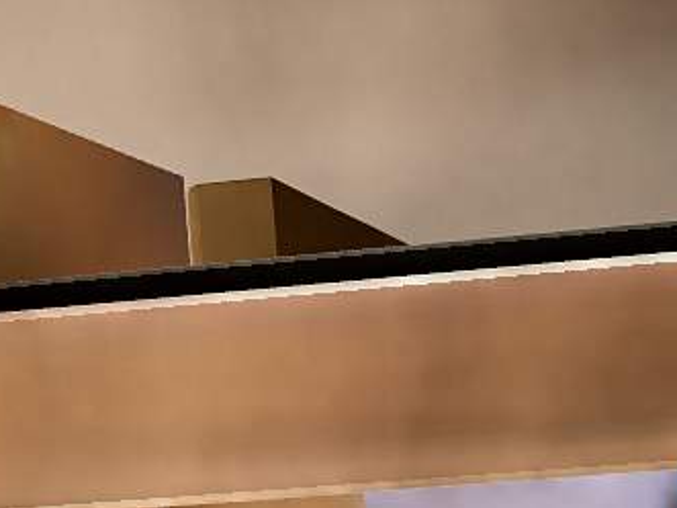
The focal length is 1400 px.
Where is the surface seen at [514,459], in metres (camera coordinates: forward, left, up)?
(0.097, -0.012, -0.014)

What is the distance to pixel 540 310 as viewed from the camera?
97mm

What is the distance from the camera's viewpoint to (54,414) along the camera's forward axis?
0.104 meters

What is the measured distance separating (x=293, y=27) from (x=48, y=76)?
0.420ft

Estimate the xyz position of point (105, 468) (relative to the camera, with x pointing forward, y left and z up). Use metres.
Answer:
(0.103, 0.017, -0.016)

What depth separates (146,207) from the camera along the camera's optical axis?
19.0 cm

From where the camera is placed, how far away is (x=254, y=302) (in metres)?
0.102

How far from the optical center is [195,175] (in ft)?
2.332

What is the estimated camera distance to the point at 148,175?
0.629 feet

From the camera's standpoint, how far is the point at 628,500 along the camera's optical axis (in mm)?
166

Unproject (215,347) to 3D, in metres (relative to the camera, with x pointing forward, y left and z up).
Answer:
(0.102, 0.009, -0.007)

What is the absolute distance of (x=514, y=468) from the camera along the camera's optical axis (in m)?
0.097

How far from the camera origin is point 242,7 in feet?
2.335
